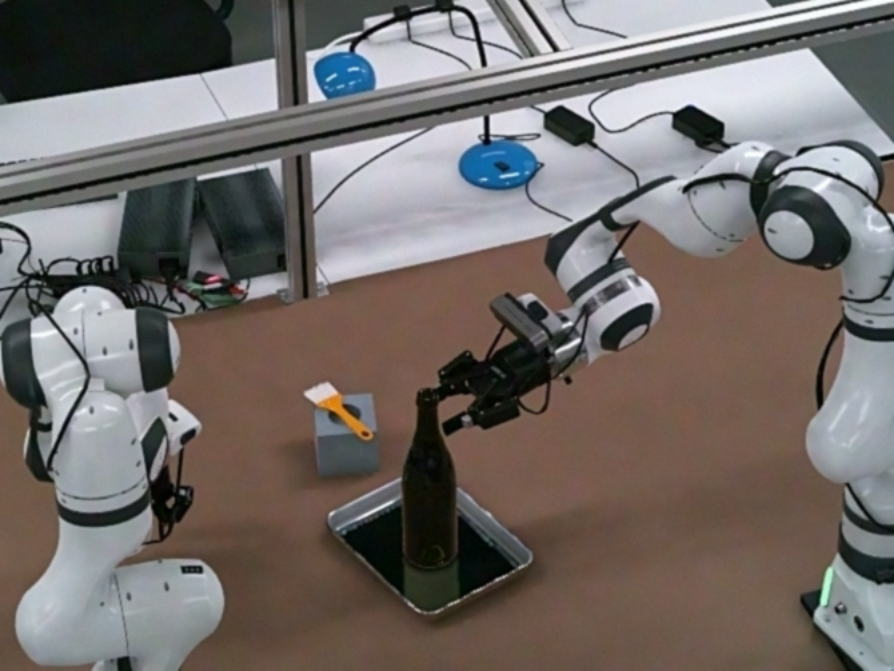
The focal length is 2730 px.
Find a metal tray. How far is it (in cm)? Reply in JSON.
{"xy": [477, 564], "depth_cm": 394.1}
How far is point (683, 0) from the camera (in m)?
5.18
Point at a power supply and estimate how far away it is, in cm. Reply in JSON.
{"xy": [247, 218], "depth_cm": 456.1}
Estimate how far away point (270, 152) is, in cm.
277.2
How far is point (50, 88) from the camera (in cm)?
544.3
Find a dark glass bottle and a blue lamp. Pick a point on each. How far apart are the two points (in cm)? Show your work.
Dark glass bottle: at (430, 512), depth ≈ 386.8 cm
Blue lamp: at (335, 72), depth ≈ 454.6 cm
Difference in the image plane ≈ 69.4 cm
Depth difference = 454.6 - 386.8 = 67.8 cm
Total distance = sqrt(difference in the image plane^2 + depth difference^2) = sqrt(69.4^2 + 67.8^2) = 97.0 cm
